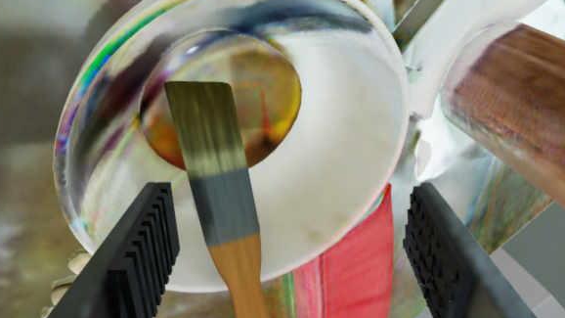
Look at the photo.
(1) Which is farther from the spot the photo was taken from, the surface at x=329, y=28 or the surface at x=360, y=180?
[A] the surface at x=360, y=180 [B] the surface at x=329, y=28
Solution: [A] the surface at x=360, y=180
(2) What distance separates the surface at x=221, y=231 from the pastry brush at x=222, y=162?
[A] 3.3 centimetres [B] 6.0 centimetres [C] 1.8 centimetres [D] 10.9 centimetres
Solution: [A] 3.3 centimetres
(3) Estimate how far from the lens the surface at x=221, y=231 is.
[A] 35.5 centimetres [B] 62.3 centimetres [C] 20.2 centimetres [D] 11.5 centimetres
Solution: [C] 20.2 centimetres
